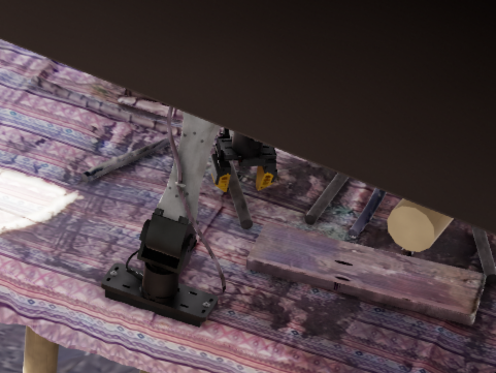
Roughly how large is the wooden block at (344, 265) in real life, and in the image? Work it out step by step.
Physical size ≈ 41.5 cm
Edge pixels: (254, 243), (480, 300)
Size in pixels = √((480 − 254)² + (300 − 243)²) = 233 px
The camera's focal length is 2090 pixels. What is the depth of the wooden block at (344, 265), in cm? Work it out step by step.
Distance from the camera = focal length × physical size ÷ size in pixels = 2090 × 41.5 ÷ 233 = 372.3 cm
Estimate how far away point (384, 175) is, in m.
1.99
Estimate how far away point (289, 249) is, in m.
3.75
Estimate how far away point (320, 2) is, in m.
2.24
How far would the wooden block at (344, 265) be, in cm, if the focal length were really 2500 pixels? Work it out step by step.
Distance from the camera = focal length × physical size ÷ size in pixels = 2500 × 41.5 ÷ 233 = 445.3 cm
